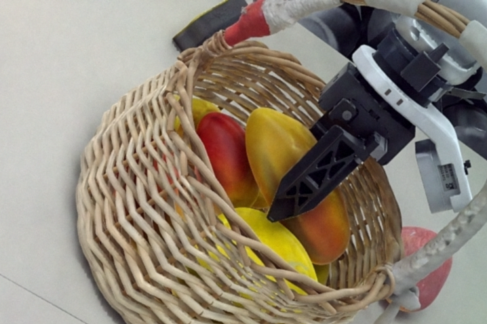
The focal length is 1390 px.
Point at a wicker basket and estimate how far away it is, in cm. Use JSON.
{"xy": [163, 321], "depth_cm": 84.7}
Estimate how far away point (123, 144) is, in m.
0.86
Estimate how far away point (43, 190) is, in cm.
88.1
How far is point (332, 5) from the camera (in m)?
0.81
